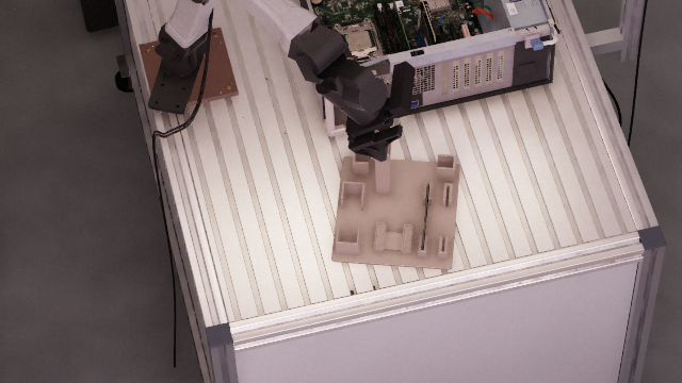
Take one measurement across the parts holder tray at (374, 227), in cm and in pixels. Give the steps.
True span: about 20.8 cm
Edges: (337, 201), (457, 210)
Span in the image = sqrt((457 - 337)^2 + (210 - 201)^2) = 120 px
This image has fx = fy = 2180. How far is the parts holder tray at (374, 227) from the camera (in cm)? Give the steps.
Depth = focal length * true span / span in the image = 2180 * 20.8 / 120 = 377.9 cm
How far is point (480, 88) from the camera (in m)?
3.892
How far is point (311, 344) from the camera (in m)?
3.766
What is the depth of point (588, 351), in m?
4.043
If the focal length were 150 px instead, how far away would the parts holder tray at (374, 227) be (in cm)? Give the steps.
Depth = focal length * true span / span in the image = 150 * 20.8 / 120 = 26.0 cm
